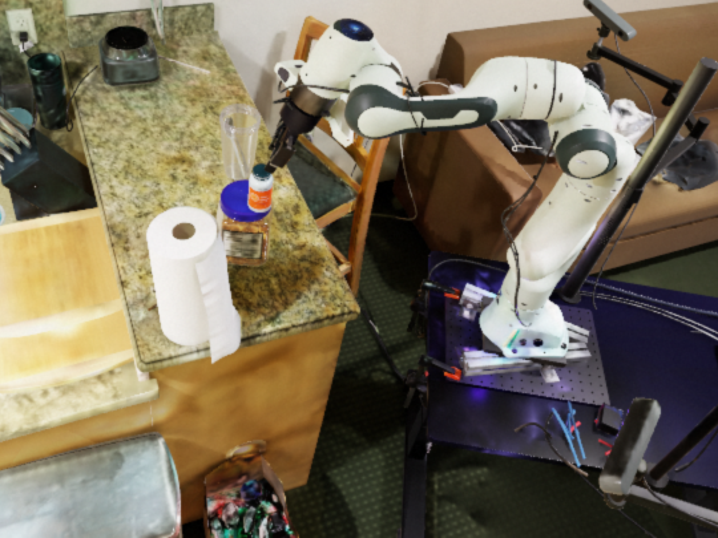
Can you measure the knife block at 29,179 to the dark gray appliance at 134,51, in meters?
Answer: 0.53
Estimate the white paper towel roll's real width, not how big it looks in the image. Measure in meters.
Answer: 0.15
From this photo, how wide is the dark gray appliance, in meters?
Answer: 0.16
